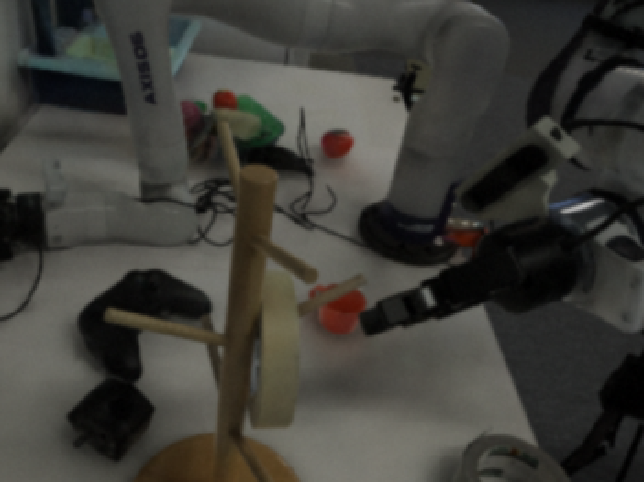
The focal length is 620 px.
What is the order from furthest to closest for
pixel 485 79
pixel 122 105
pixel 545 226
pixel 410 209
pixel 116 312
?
pixel 122 105 > pixel 410 209 > pixel 485 79 > pixel 545 226 > pixel 116 312

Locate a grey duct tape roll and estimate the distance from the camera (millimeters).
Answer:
[542,470], 604 millimeters

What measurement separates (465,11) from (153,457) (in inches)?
24.65

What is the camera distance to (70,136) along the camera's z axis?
1.09m

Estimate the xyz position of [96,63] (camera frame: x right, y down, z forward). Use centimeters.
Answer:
(-41.5, -32.7, 111.6)

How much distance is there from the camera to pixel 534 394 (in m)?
1.80

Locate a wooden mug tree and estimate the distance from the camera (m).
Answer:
(221,475), 0.499 m

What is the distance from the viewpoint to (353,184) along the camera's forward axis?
43.65 inches

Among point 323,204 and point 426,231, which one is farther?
point 323,204

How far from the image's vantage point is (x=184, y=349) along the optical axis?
0.71m

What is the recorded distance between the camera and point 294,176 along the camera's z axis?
1097 millimetres

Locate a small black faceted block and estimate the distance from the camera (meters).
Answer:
(103, 416), 0.549 meters

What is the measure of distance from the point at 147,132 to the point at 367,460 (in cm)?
46.5

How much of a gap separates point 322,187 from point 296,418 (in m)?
0.51

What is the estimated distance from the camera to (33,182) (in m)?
0.95

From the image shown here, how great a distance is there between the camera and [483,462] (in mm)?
616

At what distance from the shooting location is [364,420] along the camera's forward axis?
668 mm

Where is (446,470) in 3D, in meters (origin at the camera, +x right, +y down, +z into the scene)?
(0.125, 0.232, 0.634)

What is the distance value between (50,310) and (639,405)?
0.70 m

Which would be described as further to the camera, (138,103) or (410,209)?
(410,209)
